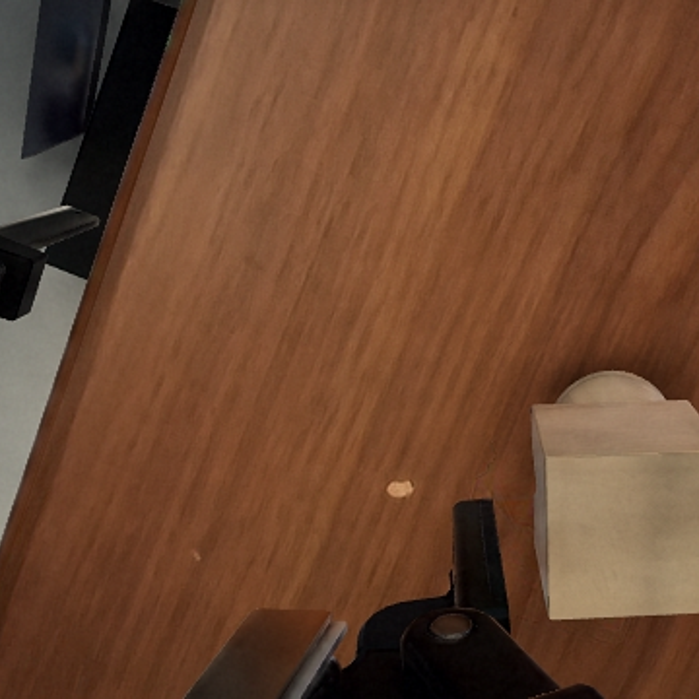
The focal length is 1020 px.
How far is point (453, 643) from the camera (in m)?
0.11
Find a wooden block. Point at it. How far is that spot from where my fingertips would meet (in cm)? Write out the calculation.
Where the fingertips would meet: at (665, 533), depth ≈ 16.8 cm
Wooden block: at (647, 550), depth ≈ 17.0 cm
Ahead = object depth − fingertip depth = 17.0 − 16.8 = 0.2 cm
Right of the fingertips ≈ -0.2 cm
Down from the fingertips ≈ 0.3 cm
Total distance = √(ahead² + right² + down²) = √(0.2² + (-0.2)² + 0.3²) = 0.4 cm
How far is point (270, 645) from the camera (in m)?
0.11
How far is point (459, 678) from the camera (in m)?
0.11
